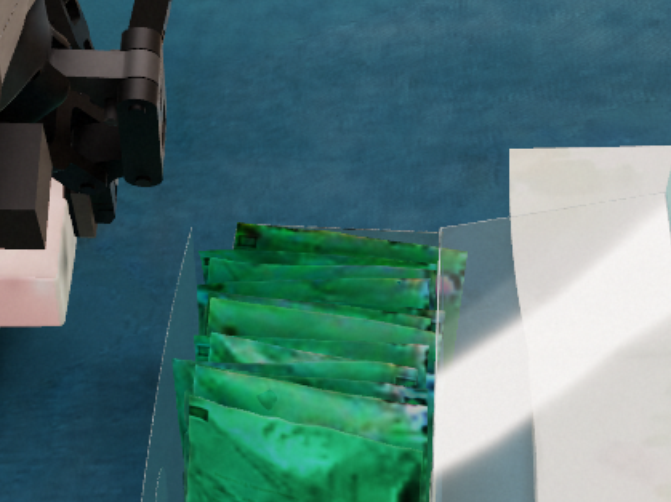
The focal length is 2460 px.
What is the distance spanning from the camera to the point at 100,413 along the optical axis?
107.6 centimetres

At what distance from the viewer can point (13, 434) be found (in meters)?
1.067

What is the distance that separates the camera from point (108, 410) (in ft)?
3.534

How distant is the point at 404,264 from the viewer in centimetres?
101.4

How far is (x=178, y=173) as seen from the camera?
1.204 metres

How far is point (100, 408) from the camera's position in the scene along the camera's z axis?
3.537 ft

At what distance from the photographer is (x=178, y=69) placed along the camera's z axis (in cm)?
127.1

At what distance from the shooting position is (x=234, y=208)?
1183 millimetres

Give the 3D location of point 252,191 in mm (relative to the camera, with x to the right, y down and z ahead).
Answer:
(-40, -29, 1193)

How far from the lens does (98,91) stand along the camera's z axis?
732 mm
